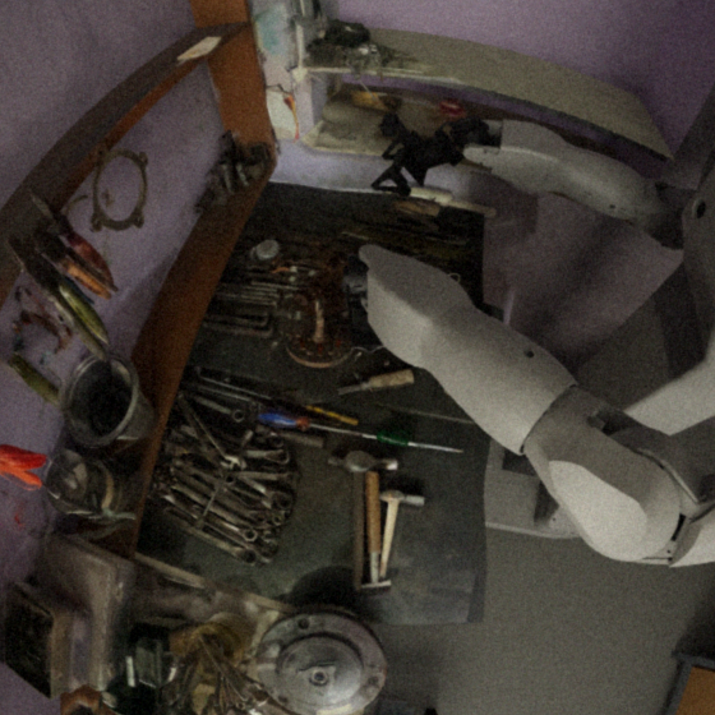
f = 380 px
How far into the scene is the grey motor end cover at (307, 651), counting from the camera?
around 43.4 cm

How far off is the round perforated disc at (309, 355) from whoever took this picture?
around 69.5 cm

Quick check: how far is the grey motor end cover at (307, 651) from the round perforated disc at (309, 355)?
around 50.6 cm

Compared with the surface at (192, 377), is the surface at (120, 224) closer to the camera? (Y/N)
Y

